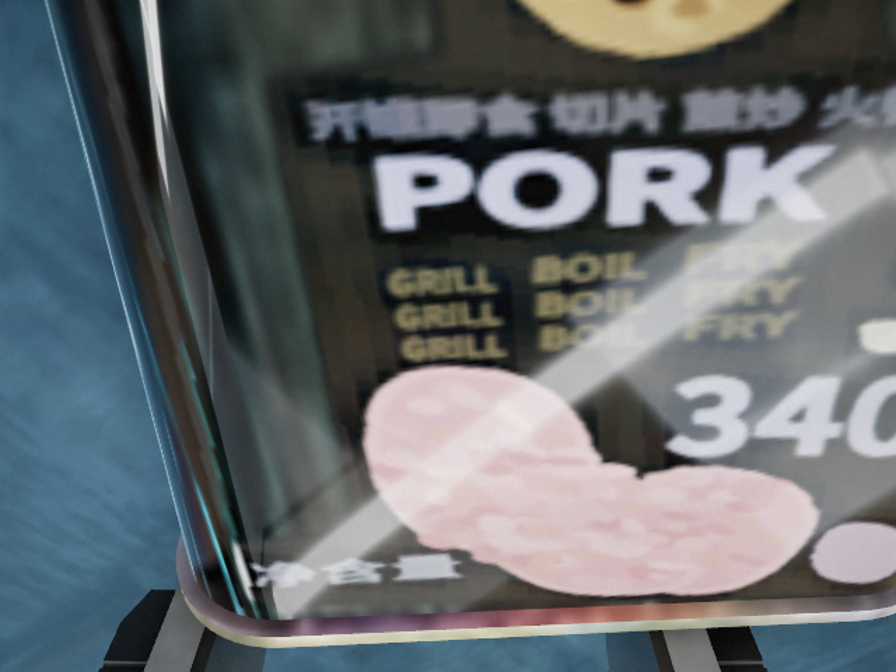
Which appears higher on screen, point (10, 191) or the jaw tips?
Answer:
point (10, 191)
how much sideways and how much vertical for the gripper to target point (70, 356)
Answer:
5.9 centimeters to the left; 1.9 centimeters up
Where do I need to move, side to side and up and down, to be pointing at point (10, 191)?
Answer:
6.0 centimeters to the left; 4.7 centimeters up
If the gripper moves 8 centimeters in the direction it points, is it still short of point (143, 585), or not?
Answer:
no
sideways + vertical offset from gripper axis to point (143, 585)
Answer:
5.8 centimeters to the left; 3.5 centimeters down
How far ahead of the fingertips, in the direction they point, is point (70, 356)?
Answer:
3.5 centimeters
